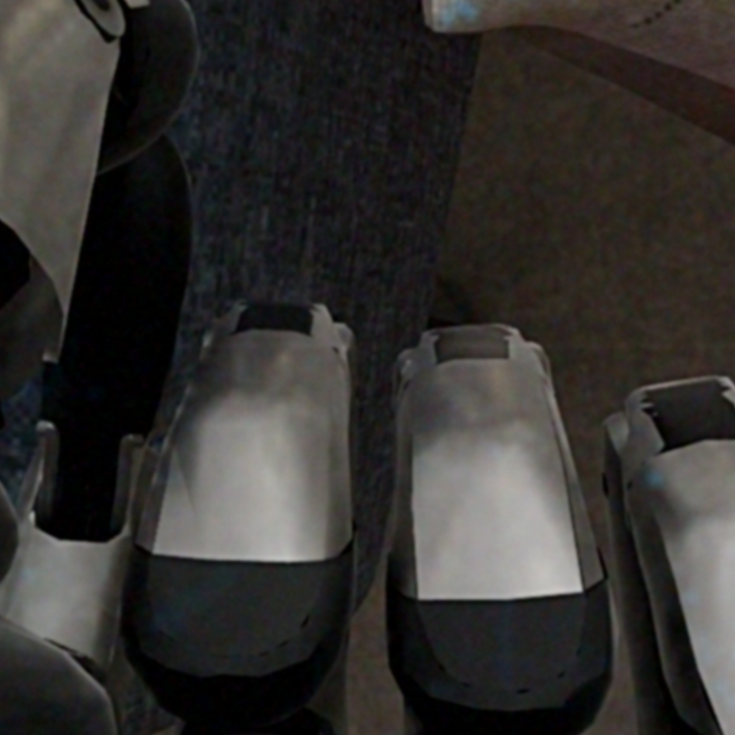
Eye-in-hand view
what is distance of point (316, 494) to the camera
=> 6.9 cm
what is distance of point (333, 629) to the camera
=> 6.2 cm
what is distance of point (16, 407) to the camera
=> 20.0 cm
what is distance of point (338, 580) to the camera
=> 6.5 cm
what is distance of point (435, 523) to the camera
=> 6.8 cm
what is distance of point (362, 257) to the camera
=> 27.0 cm
